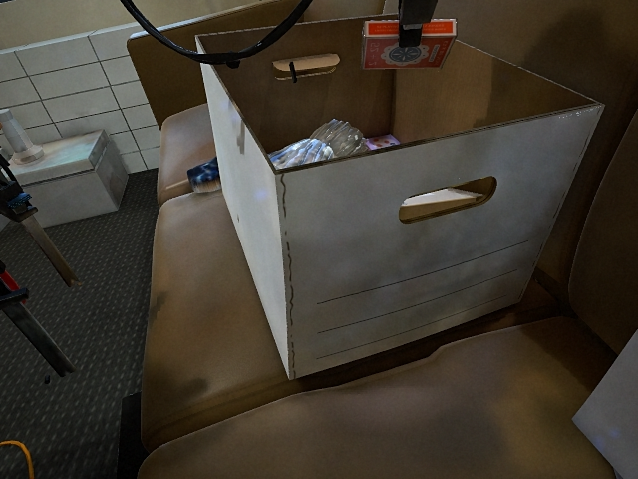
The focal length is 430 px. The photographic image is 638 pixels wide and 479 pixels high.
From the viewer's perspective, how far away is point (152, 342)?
570mm

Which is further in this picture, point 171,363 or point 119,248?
point 119,248

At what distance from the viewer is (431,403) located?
42.5 cm

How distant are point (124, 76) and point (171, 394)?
5.892 feet

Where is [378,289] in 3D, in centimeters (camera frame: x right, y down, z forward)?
(5.8, 4.9, 41.7)

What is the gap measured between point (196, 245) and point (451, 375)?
1.431 ft

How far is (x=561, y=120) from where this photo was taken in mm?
375

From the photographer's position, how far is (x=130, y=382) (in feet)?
3.558

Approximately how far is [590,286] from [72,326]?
135.2 cm

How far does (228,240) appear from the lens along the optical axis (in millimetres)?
674

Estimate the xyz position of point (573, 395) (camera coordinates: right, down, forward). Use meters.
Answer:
(0.246, 0.151, 0.412)

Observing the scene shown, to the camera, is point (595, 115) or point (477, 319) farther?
point (477, 319)

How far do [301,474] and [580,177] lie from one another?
0.406 metres

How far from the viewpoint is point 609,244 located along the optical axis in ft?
1.349

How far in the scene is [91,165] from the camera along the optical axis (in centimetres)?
171.4

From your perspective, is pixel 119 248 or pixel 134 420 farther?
pixel 119 248

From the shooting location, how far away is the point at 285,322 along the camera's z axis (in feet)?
1.344
